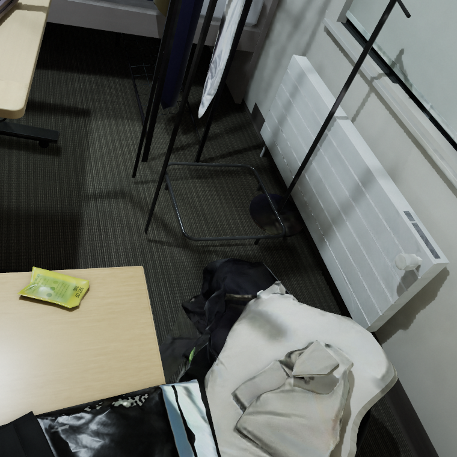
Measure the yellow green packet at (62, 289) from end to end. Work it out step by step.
Real size ≈ 8.9 cm
Edge pixels: (30, 281), (83, 295)
Apparent size = √((83 - 30)² + (295 - 281)²) = 55 px
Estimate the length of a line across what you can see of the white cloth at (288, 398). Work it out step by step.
Real size ≈ 29.1 cm
Edge pixels: (234, 398), (347, 398)
Apparent size = 347 - 234 = 113 px
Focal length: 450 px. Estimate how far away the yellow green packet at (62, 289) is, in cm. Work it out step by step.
Distance from the camera = focal length · real size / apparent size = 450 · 8.9 / 55 = 72.8 cm
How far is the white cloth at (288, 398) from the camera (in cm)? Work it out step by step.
Distance from the camera = focal length · real size / apparent size = 450 · 29.1 / 113 = 115.9 cm
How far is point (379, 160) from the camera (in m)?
1.704
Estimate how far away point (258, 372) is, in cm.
122.9
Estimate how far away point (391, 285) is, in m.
1.524
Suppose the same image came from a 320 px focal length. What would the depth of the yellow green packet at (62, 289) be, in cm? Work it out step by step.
Distance from the camera = focal length · real size / apparent size = 320 · 8.9 / 55 = 51.8 cm
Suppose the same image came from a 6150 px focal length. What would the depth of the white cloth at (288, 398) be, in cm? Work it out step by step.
Distance from the camera = focal length · real size / apparent size = 6150 · 29.1 / 113 = 1583.8 cm
